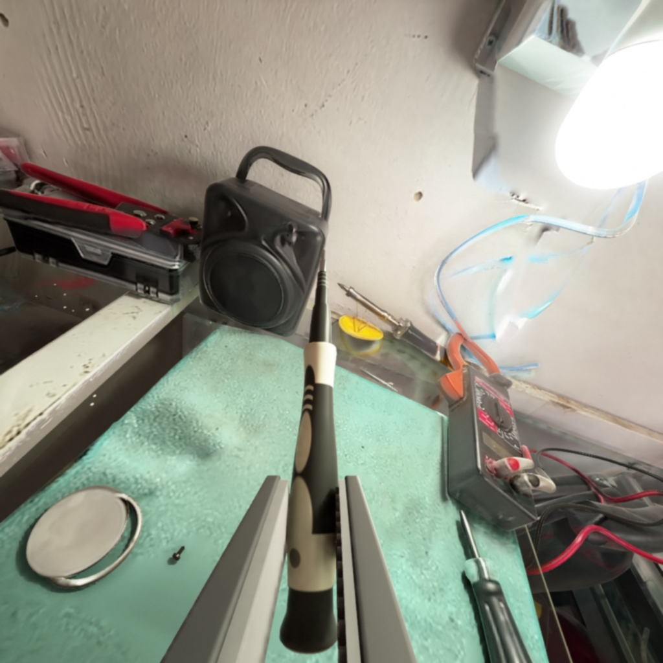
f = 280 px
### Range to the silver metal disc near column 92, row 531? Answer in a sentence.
As far as I can tell, the silver metal disc near column 92, row 531 is 5.6 inches from the camera.

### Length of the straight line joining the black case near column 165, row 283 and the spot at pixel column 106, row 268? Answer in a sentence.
distance from the black case near column 165, row 283 to the spot at pixel column 106, row 268 is roughly 2.2 inches

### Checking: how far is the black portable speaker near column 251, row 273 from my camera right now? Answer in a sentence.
Along the camera's viewing axis, the black portable speaker near column 251, row 273 is 9.8 inches out.

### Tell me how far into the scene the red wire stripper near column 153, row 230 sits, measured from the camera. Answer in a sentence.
The z-distance from the camera to the red wire stripper near column 153, row 230 is 10.0 inches.

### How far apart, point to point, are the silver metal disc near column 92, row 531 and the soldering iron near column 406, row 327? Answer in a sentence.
The silver metal disc near column 92, row 531 and the soldering iron near column 406, row 327 are 12.1 inches apart.

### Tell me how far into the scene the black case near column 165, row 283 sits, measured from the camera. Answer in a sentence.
The image puts the black case near column 165, row 283 at a depth of 10.8 inches.

